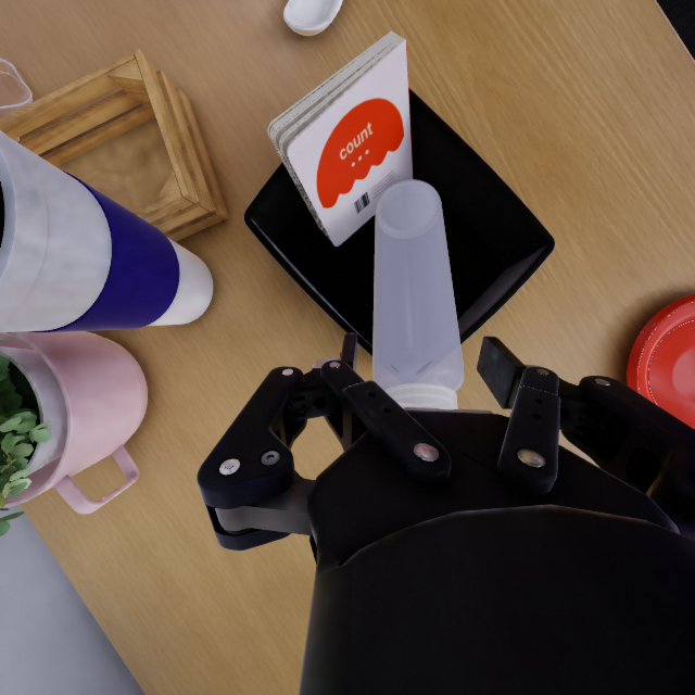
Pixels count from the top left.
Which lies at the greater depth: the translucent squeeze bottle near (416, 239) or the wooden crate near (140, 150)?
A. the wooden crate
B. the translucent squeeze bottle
A.
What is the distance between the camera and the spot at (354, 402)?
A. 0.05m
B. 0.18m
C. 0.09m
C.
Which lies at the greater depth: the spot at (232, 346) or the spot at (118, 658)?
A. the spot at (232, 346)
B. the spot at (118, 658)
B.
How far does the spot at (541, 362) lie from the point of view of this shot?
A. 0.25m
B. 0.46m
A.
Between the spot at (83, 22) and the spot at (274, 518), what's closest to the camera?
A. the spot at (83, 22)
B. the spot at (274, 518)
B.
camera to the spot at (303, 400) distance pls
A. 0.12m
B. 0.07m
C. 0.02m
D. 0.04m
A.
